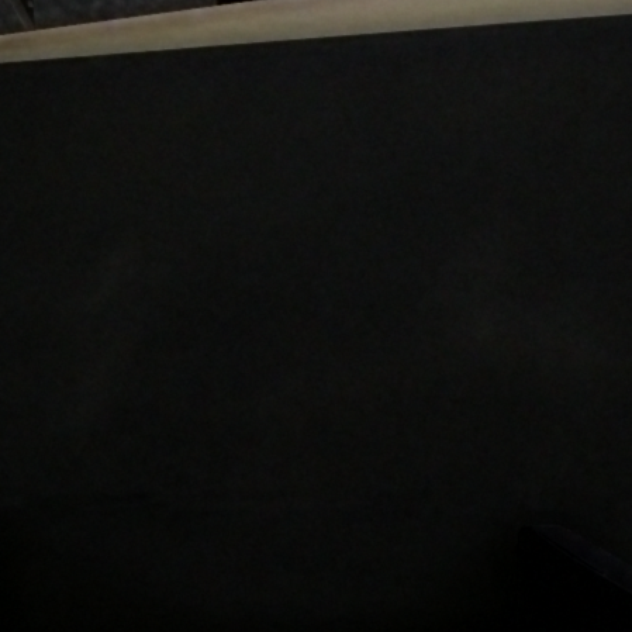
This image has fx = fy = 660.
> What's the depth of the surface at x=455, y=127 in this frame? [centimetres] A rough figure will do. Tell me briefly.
12 cm or so.
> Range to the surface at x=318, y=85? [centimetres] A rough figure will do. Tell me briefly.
About 12 cm.
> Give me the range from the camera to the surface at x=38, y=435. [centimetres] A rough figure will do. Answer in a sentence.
I'd estimate 11 cm.
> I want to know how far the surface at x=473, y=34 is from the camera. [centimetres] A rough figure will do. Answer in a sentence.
I'd estimate 12 cm.
